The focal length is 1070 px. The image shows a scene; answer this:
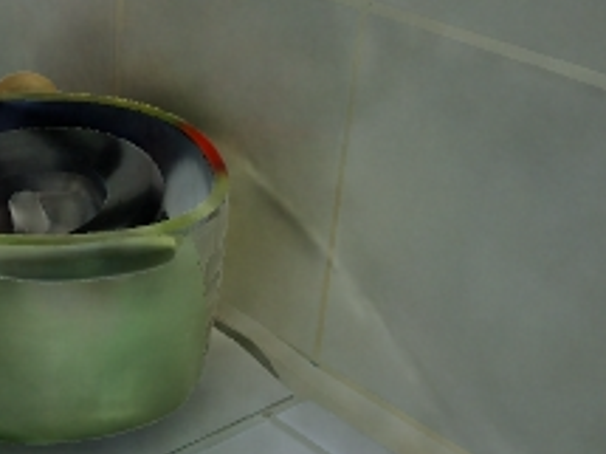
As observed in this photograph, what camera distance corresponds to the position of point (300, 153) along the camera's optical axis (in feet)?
1.06

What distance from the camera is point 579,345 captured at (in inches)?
10.64

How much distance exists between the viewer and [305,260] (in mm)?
332

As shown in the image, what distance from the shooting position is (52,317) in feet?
0.87

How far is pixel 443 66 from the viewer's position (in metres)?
0.28

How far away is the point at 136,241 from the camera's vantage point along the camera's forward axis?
0.840 feet

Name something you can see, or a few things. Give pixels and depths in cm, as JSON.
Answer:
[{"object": "round container", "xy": [9, 353], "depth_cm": 26.8}]

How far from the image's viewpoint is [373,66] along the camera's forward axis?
0.968 ft

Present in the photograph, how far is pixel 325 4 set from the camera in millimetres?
302

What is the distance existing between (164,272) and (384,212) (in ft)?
0.22

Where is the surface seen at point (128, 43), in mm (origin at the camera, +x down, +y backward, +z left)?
(-63, -369, 60)

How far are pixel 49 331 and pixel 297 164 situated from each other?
0.315 feet

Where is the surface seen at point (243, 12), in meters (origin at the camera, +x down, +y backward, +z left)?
(-0.065, -0.325, 0.018)

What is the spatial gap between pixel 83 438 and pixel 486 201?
125 mm
